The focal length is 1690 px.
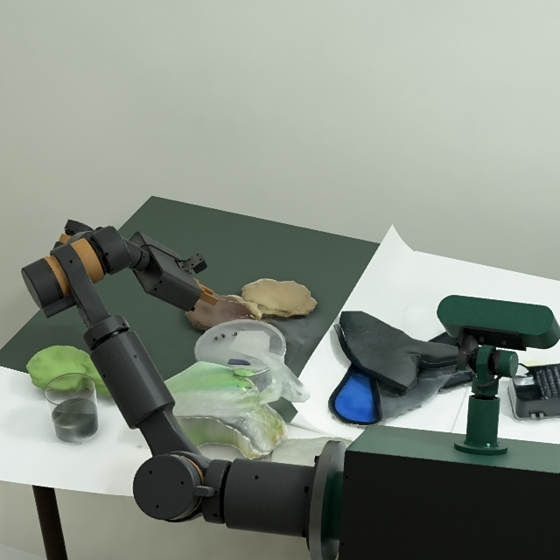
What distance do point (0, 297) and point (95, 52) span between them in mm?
719

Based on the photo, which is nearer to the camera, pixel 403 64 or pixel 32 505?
pixel 403 64

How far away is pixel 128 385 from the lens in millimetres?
2312

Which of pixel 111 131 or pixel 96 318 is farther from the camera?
pixel 111 131

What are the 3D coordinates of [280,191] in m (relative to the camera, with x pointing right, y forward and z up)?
(0.001, 3.412, 0.179)

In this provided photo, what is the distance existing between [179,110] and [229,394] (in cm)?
83.5

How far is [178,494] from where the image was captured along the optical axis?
2.174m

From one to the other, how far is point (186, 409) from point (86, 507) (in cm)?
122.0

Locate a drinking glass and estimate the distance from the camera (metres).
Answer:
[66,416], 2.779 metres

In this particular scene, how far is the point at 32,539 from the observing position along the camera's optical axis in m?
3.801

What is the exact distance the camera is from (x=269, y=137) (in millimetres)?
3346

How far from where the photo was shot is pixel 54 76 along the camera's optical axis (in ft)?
11.209

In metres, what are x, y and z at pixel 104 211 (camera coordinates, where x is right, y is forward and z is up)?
(-0.371, 3.578, 0.145)

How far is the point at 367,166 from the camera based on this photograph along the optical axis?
10.882ft

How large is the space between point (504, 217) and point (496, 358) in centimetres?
121.3

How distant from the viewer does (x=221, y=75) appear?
3.296 m

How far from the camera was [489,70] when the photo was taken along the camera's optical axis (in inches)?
122.67

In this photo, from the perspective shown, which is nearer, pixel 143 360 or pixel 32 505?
pixel 143 360
